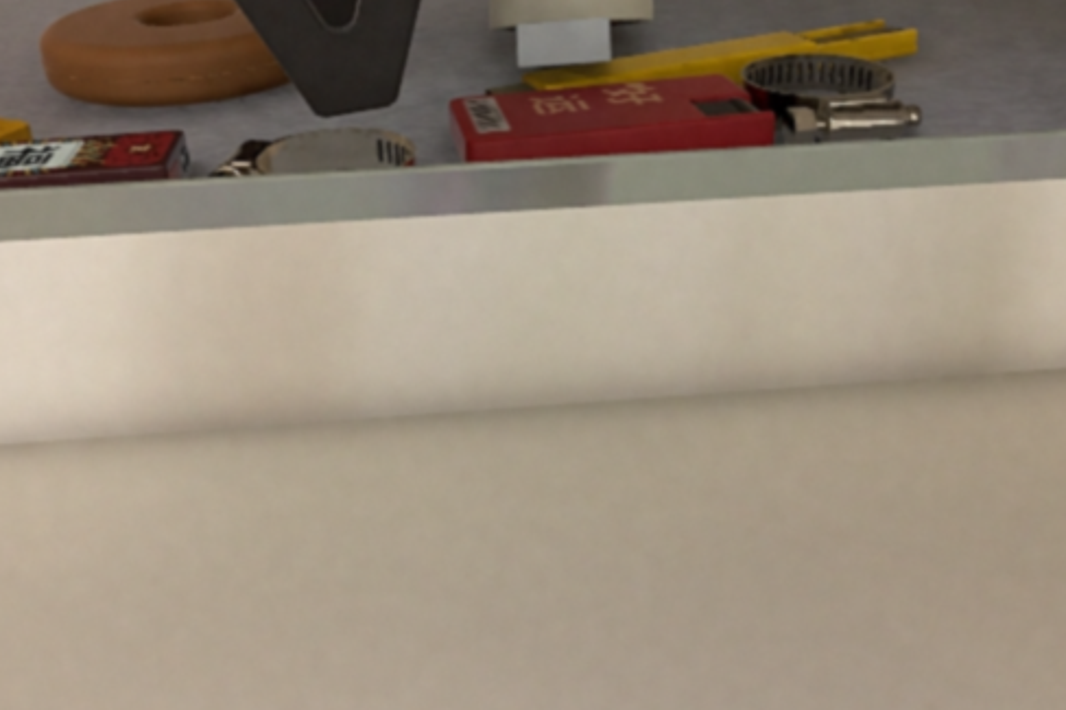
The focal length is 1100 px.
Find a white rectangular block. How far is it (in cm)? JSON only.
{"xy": [558, 42], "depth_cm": 27.0}
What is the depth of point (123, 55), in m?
0.29
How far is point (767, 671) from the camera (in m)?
0.11
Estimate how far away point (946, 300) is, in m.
0.15
